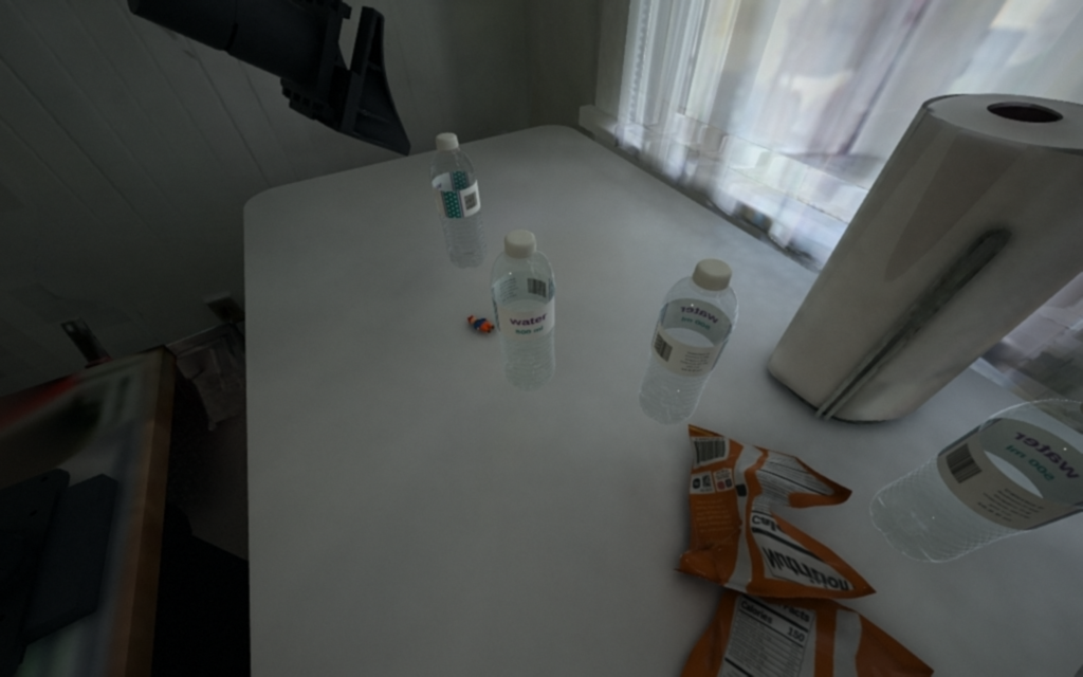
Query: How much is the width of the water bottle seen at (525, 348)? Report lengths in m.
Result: About 0.060 meters.
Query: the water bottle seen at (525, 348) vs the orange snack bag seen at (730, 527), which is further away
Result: The water bottle.
